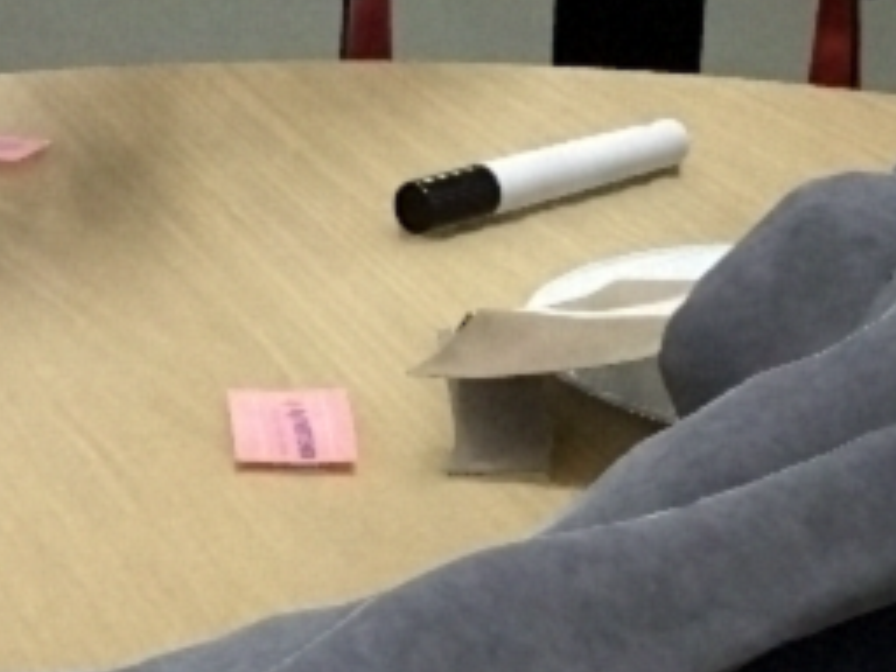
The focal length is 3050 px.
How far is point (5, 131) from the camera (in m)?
1.157
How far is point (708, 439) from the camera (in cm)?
64.4
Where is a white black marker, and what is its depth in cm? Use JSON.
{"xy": [561, 180], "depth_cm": 107.1}
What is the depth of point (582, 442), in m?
0.854
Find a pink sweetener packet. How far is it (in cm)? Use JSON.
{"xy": [316, 439], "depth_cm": 84.4}
